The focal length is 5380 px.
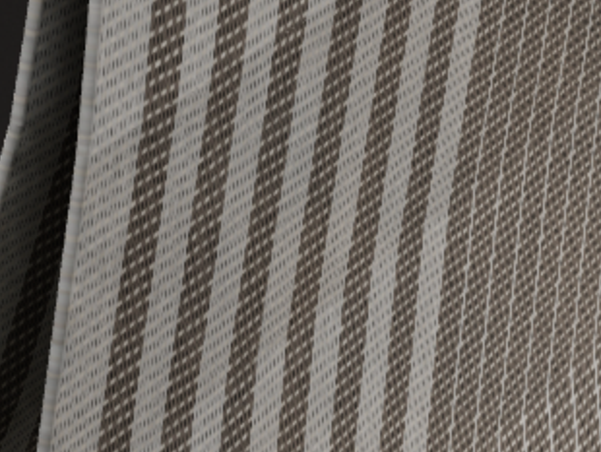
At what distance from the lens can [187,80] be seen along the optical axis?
0.613 meters

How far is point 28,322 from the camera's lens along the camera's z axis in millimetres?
618

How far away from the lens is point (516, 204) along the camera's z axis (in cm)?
77.3

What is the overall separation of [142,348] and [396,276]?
0.104 metres

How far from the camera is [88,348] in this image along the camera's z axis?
0.601m

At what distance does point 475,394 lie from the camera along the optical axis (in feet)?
2.524

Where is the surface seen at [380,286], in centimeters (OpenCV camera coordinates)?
(1.1, 0.8, 71.3)

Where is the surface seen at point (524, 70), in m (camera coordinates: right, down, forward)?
(0.032, -0.022, 0.761)

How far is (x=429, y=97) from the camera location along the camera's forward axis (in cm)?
71.6

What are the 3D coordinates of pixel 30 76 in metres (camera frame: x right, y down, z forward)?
(-0.029, -0.016, 0.586)

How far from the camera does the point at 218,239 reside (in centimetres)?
63.9

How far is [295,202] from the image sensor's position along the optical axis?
0.667 m

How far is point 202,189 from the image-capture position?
628 mm
